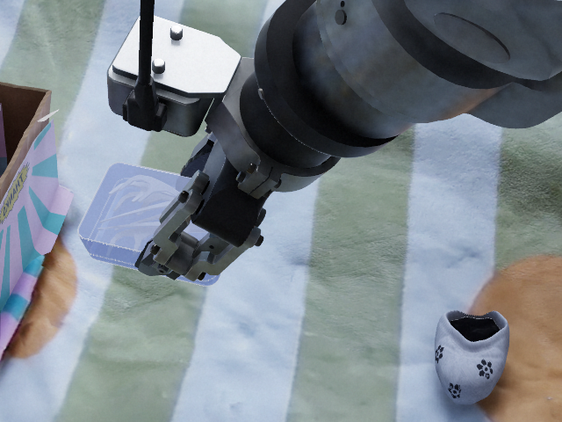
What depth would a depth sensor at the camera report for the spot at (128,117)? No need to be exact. 0.39 m
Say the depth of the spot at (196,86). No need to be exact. 0.39 m
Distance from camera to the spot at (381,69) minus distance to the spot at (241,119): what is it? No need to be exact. -0.08 m
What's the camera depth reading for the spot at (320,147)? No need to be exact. 0.36 m
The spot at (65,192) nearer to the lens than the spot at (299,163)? no
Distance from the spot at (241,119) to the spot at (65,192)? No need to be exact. 0.36 m
